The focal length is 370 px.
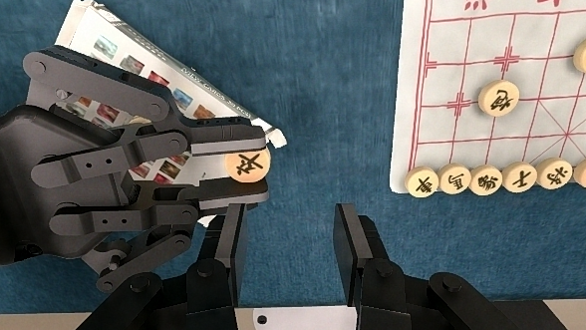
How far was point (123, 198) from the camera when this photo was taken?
18.4 centimetres

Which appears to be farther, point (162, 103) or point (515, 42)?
point (515, 42)

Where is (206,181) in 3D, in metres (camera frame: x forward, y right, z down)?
(0.209, -0.049, 0.010)

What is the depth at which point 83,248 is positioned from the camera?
0.189 metres

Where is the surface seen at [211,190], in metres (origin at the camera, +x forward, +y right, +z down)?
(0.199, -0.044, 0.014)

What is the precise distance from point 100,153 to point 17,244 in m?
0.071

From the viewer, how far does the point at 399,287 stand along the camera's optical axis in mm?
107

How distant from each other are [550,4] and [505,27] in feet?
0.097

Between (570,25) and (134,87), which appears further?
(570,25)

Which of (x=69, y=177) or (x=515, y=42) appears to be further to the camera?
(x=515, y=42)

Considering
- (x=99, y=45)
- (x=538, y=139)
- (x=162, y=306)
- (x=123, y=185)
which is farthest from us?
(x=538, y=139)

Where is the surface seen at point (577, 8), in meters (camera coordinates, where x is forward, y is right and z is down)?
(0.257, 0.190, -0.104)

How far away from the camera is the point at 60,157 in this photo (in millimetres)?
164

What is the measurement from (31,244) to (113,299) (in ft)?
0.390

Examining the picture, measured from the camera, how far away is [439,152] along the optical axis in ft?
0.978

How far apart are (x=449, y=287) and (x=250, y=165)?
12.3 cm

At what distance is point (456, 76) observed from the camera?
273mm

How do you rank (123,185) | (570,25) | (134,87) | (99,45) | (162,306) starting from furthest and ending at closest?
(570,25), (99,45), (123,185), (134,87), (162,306)

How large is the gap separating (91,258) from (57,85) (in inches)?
3.85

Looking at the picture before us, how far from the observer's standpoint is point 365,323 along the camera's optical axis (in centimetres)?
8.9

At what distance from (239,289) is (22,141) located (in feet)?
0.393

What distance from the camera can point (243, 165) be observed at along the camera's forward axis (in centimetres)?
20.2

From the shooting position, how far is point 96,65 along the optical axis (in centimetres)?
16.9
